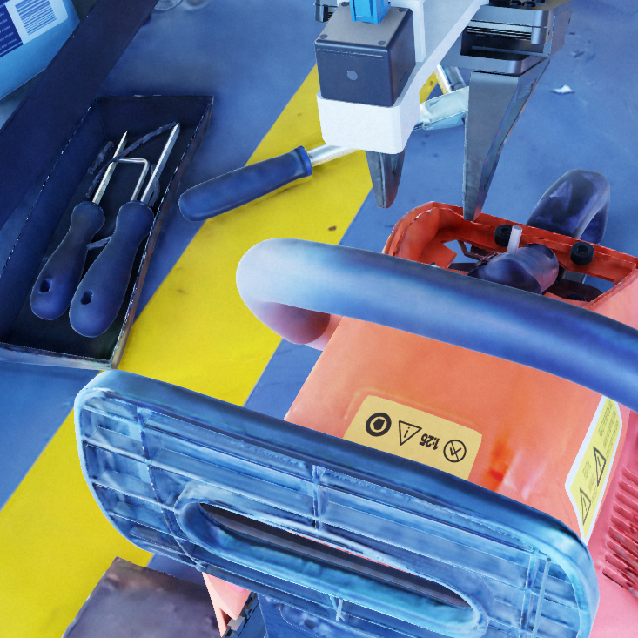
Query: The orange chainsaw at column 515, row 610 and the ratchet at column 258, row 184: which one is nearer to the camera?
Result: the orange chainsaw
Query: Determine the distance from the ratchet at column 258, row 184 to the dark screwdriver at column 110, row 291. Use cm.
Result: 13.9 cm
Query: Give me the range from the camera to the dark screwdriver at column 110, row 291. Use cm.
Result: 70.5 cm
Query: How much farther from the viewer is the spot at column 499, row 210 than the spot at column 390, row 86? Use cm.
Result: 37.6 cm
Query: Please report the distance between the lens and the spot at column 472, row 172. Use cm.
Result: 47.4 cm
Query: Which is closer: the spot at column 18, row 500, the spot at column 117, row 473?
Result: the spot at column 117, row 473
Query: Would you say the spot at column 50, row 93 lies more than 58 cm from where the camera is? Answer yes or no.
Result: yes
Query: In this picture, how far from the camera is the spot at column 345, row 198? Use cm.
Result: 77.8 cm
